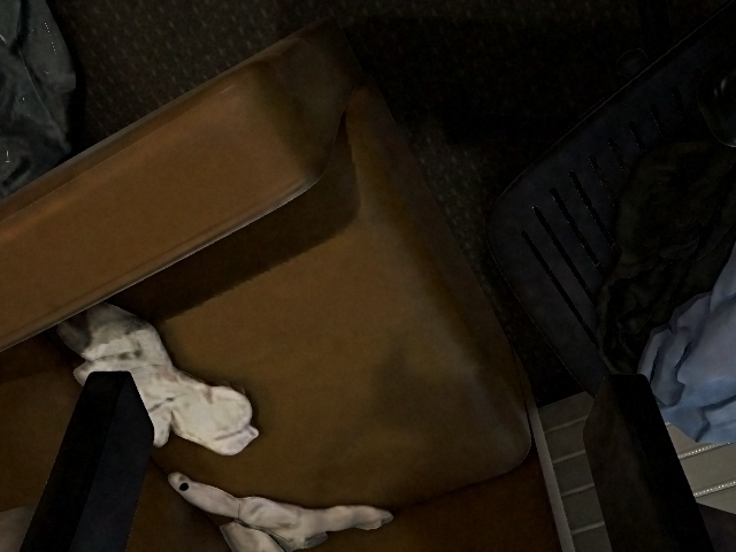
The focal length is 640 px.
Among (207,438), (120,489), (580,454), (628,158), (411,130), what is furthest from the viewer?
(411,130)

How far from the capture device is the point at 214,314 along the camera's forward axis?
2.749 ft

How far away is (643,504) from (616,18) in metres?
1.120

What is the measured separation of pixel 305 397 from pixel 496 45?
66.7 cm

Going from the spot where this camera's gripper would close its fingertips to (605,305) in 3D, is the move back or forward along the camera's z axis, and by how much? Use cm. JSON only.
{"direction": "forward", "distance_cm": 62.7}

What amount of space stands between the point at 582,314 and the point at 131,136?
0.552 m

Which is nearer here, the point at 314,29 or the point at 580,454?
the point at 314,29

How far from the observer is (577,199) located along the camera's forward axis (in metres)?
0.712

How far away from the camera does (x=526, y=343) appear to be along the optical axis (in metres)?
1.341

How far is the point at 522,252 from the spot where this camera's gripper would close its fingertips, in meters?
0.643

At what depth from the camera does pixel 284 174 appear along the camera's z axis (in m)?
0.494

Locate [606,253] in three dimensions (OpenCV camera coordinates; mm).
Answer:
(279, -26, 746)

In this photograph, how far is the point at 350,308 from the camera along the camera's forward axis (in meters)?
0.820

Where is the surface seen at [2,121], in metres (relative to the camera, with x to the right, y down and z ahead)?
(-0.664, -0.281, 1.162)

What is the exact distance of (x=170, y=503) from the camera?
0.939 metres

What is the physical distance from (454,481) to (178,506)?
0.412 metres

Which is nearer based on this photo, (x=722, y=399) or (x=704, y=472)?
(x=722, y=399)

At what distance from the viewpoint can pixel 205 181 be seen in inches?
19.52

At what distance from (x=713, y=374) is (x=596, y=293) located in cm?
15.2

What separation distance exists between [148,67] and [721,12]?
90.8cm

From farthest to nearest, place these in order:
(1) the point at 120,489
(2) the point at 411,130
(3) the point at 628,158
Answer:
(2) the point at 411,130 > (3) the point at 628,158 > (1) the point at 120,489

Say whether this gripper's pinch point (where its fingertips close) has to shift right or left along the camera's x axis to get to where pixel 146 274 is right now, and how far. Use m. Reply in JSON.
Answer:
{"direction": "left", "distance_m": 0.186}

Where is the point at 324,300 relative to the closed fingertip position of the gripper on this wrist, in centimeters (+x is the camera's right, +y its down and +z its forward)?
(-5.5, 1.7, 68.6)

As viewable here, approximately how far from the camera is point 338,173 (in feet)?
2.446

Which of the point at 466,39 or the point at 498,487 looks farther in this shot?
the point at 466,39

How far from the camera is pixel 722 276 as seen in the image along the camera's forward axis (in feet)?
2.382

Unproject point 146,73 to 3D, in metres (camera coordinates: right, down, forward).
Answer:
(-0.396, -0.363, 1.143)
